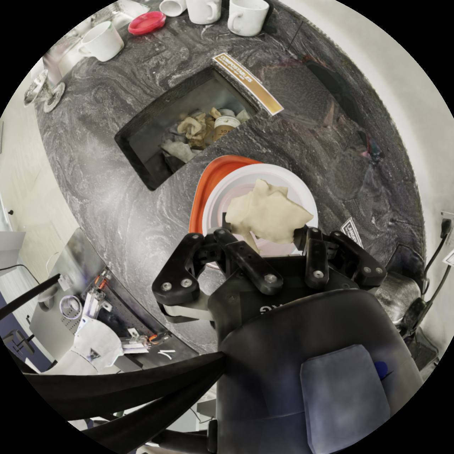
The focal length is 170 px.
Operator: lateral/vertical alignment correction for the white mug located at (247,32)
A) right: 0.012 meters; up: 0.354 meters
B) right: 0.012 meters; down: 0.354 meters
Robot: A
Operator: Moving forward 0.5 meters along where it's aimed, does the hand stay short of the white mug located at (247,32)?
A) No
B) Yes
Robot: A
